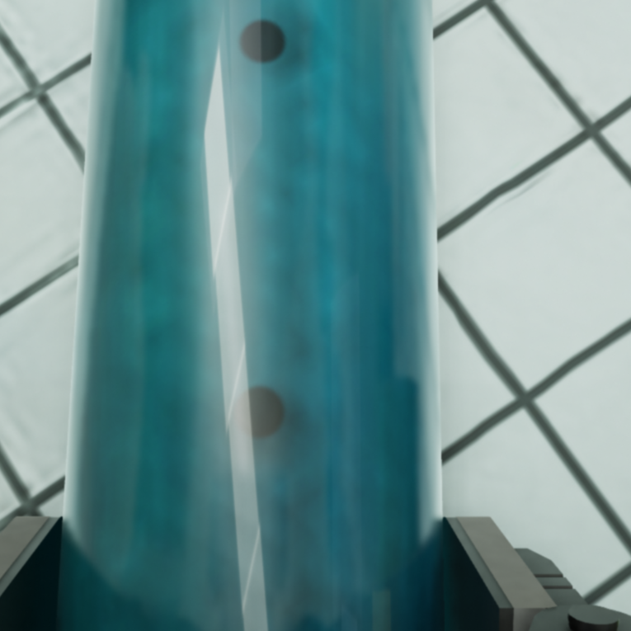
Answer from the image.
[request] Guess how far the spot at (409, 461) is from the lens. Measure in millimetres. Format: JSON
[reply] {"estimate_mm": 118}
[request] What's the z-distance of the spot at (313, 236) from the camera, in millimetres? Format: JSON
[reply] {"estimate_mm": 116}
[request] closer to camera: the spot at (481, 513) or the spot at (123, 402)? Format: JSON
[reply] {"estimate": "spot at (123, 402)"}
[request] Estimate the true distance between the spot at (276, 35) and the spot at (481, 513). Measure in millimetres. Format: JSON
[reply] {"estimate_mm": 103}
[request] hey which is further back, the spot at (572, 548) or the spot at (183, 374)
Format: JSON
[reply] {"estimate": "spot at (572, 548)"}
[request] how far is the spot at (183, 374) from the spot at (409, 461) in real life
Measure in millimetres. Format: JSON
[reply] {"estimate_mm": 31}
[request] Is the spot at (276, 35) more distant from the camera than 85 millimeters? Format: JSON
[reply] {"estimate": true}
